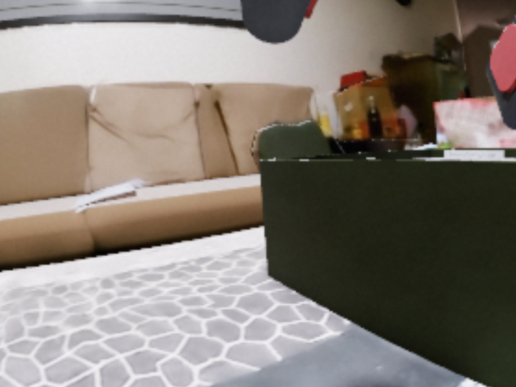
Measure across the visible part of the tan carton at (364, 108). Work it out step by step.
Real size ~ 37.0 cm
Edge pixels: (336, 111), (395, 106)
Apparent size = sqrt((395 - 336)**2 + (111 - 106)**2) = 59 px
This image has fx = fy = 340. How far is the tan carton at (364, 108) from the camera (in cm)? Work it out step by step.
Distance = focal length * real size / apparent size = 340 * 37.0 / 59 = 213.2 cm
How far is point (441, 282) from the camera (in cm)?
16.7
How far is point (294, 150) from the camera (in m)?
1.687
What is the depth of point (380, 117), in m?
2.008
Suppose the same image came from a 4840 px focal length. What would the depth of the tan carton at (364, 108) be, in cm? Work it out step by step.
Distance = focal length * real size / apparent size = 4840 * 37.0 / 59 = 3035.3 cm
